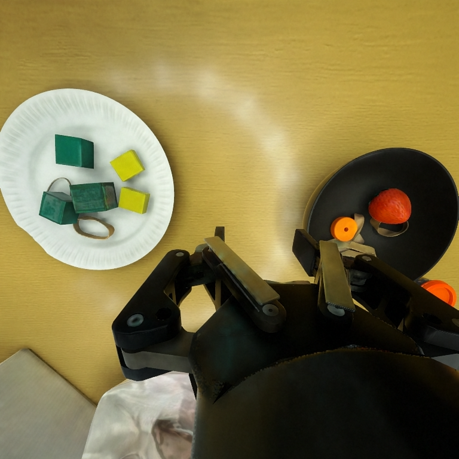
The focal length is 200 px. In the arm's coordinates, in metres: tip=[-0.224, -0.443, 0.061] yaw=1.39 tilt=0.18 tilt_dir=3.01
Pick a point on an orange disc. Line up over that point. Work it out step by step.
Orange disc: at (340, 233)
Spot straight below the gripper: (245, 215)
Error right in the image ≈ 0.133 m
Error up in the image ≈ -0.018 m
Image right, in the arm's axes = (cos(yaw), sin(yaw)) = (cos(1.39), sin(1.39)) = (0.180, 0.984)
Image up, in the arm's axes = (-sin(yaw), cos(yaw)) = (-0.984, 0.180)
Move = error right × image right + error up × image up = 0.133 × (0.180, 0.984) + (-0.018) × (-0.984, 0.180) = (0.042, 0.128) m
Goal = tip + move = (-0.224, -0.443) + (0.042, 0.128) = (-0.182, -0.315) m
Length of the move = √(0.042² + 0.128²) = 0.135 m
Lined up already (within 0.02 m)? 0.135 ≥ 0.02, so no
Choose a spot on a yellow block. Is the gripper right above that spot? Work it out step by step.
Yellow block: at (129, 159)
Spot straight below the gripper: (245, 215)
Error right in the image ≈ -0.154 m
Error up in the image ≈ 0.070 m
Image right, in the arm's axes = (cos(yaw), sin(yaw)) = (cos(1.39), sin(1.39)) = (0.180, 0.984)
Image up, in the arm's axes = (-sin(yaw), cos(yaw)) = (-0.984, 0.180)
Move = error right × image right + error up × image up = -0.154 × (0.180, 0.984) + 0.070 × (-0.984, 0.180) = (-0.097, -0.139) m
Goal = tip + move = (-0.224, -0.443) + (-0.097, -0.139) = (-0.321, -0.582) m
Length of the move = √((-0.097)² + (-0.139)²) = 0.169 m
Lined up (within 0.02 m)? 0.169 ≥ 0.02, so no
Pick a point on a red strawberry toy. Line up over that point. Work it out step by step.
Red strawberry toy: at (398, 205)
Spot straight below the gripper: (245, 215)
Error right in the image ≈ 0.179 m
Error up in the image ≈ 0.025 m
Image right, in the arm's axes = (cos(yaw), sin(yaw)) = (cos(1.39), sin(1.39)) = (0.180, 0.984)
Image up, in the arm's axes = (-sin(yaw), cos(yaw)) = (-0.984, 0.180)
Move = error right × image right + error up × image up = 0.179 × (0.180, 0.984) + 0.025 × (-0.984, 0.180) = (0.008, 0.181) m
Goal = tip + move = (-0.224, -0.443) + (0.008, 0.181) = (-0.216, -0.262) m
Length of the move = √(0.008² + 0.181²) = 0.181 m
Lined up already (within 0.02 m)? 0.181 ≥ 0.02, so no
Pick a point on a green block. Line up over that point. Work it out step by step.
Green block: at (60, 213)
Spot straight below the gripper: (245, 215)
Error right in the image ≈ -0.235 m
Error up in the image ≈ 0.003 m
Image right, in the arm's axes = (cos(yaw), sin(yaw)) = (cos(1.39), sin(1.39)) = (0.180, 0.984)
Image up, in the arm's axes = (-sin(yaw), cos(yaw)) = (-0.984, 0.180)
Move = error right × image right + error up × image up = -0.235 × (0.180, 0.984) + 0.003 × (-0.984, 0.180) = (-0.045, -0.231) m
Goal = tip + move = (-0.224, -0.443) + (-0.045, -0.231) = (-0.269, -0.674) m
Length of the move = √((-0.045)² + (-0.231)²) = 0.235 m
Lined up already (within 0.02 m)? 0.235 ≥ 0.02, so no
